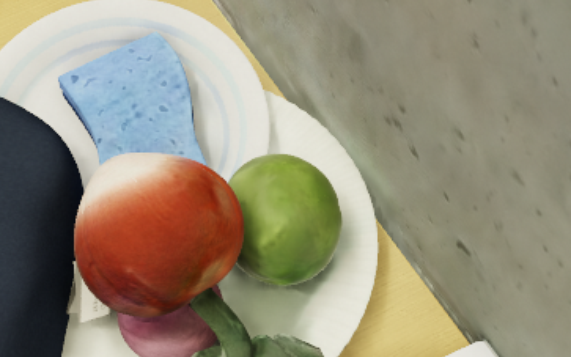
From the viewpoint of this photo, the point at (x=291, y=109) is 673mm away.
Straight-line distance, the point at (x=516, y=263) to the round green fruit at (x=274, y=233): 122mm.
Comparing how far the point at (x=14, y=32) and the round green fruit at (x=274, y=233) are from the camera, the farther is the point at (x=14, y=32).
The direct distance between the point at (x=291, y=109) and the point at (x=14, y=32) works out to 195mm.
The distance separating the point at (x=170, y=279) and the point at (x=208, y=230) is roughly 28mm.
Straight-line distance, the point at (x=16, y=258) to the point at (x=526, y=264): 240mm.
